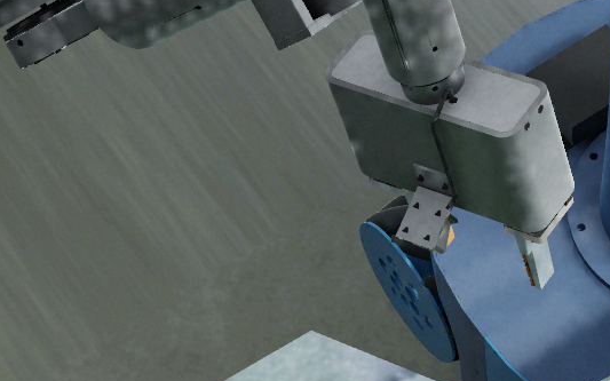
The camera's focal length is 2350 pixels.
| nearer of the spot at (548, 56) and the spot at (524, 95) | spot at (524, 95) |
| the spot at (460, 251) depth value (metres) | 2.45 |
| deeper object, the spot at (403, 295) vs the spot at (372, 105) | spot at (403, 295) |
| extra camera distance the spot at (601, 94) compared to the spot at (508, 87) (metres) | 1.14 |
